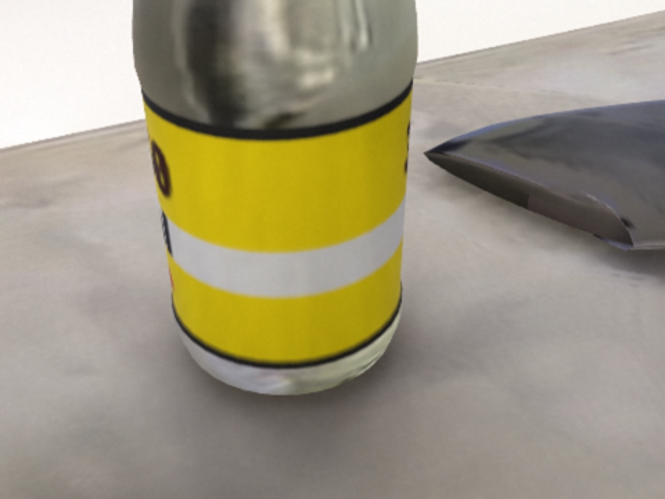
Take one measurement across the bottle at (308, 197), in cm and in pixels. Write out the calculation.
Real size: about 6.4 cm
Edge pixels: (158, 197), (405, 197)
Apparent size = 405 - 158 = 247 px
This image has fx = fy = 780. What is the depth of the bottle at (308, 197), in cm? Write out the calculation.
Distance from the camera = focal length * real size / apparent size = 780 * 6.4 / 247 = 20.2 cm
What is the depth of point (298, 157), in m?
0.177
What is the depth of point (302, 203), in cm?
18.4
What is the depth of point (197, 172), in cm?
18.5
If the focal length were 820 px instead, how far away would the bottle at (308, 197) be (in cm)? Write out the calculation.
Distance from the camera = focal length * real size / apparent size = 820 * 6.4 / 247 = 21.2 cm
